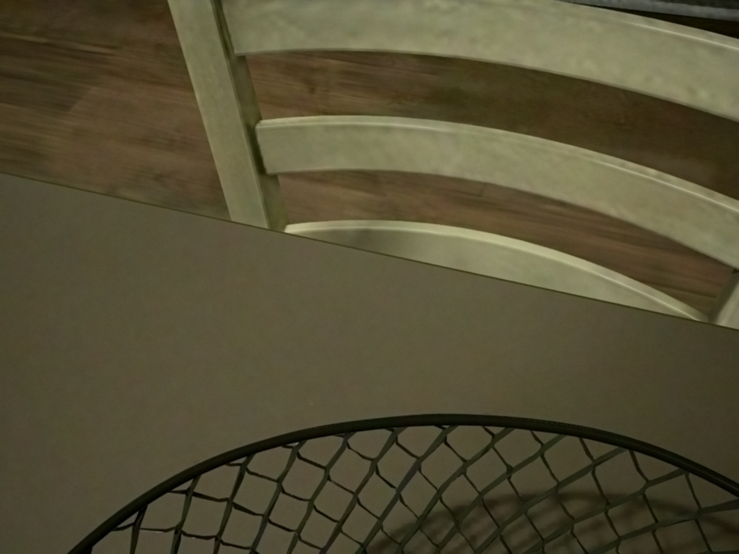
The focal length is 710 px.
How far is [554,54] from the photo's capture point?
47.0 centimetres

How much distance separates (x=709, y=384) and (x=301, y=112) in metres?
1.78

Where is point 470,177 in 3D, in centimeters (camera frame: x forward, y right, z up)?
(55.7, 7.9, 7.8)

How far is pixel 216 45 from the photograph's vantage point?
493mm

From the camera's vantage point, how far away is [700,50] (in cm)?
42.3

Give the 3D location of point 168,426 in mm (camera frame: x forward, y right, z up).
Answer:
(293, -83, -62)

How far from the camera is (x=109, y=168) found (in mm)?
1868

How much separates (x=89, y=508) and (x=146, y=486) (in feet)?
0.07

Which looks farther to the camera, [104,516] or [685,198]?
[685,198]

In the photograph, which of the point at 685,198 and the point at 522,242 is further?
the point at 522,242

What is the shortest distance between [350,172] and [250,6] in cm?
130.1

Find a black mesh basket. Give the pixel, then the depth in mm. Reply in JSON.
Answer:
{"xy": [497, 421], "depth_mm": 167}

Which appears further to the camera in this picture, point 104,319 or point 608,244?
point 608,244

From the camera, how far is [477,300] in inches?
12.77

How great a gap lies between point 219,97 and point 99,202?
0.17 m

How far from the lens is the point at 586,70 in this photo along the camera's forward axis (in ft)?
1.53

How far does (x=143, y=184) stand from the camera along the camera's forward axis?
181.5 cm

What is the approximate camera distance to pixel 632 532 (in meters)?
0.17
